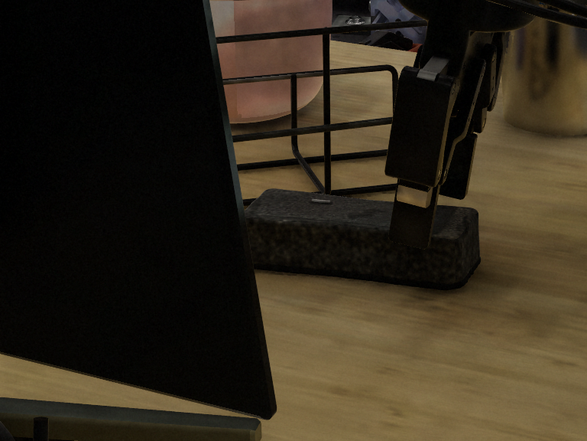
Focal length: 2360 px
Operator: Which sits in front relative to the camera, the black wire rack located at (403, 24) or the surface at (240, 294)? Reply in plain English.
Robot: The surface at (240, 294) is closer.
Operator: Is it the surface at (392, 341) or the surface at (319, 176) that's closer to the camera? Reply in plain English.
Robot: The surface at (392, 341), I think.
Operator: Depth to the surface at (119, 436), please. In m, please. Reply in plain English.
Robot: Somewhere near 1.08 metres.
Operator: Quick one: depth of the surface at (505, 104)? In m, please. Reply in plain English.
Robot: 1.51 metres from the camera.
Operator: Tell me whether the surface at (229, 92) is closer to the camera than the surface at (270, 293). Answer yes or no.
Robot: no
Operator: The surface at (392, 341) from the surface at (240, 294), distance? In m, please. Reply in plain English.
Robot: Best guess: 0.28 metres.
